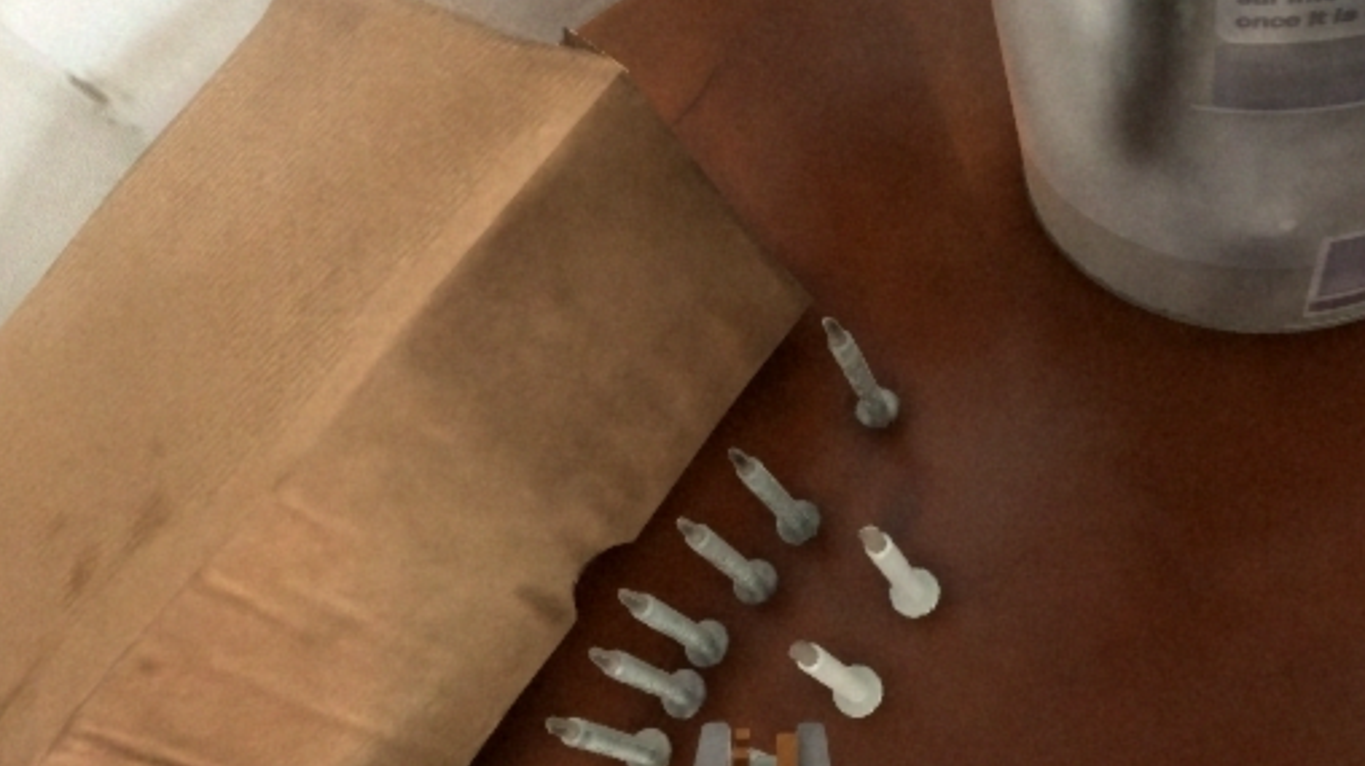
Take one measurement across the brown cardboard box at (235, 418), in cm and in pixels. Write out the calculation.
Actual span ≈ 17.2 cm
Edges: (42, 277), (553, 650)
Span in the image = √((553 - 42)² + (650 - 277)²) = 633 px
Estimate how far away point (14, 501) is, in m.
0.24
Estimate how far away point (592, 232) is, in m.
0.24
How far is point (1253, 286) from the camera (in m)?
0.25
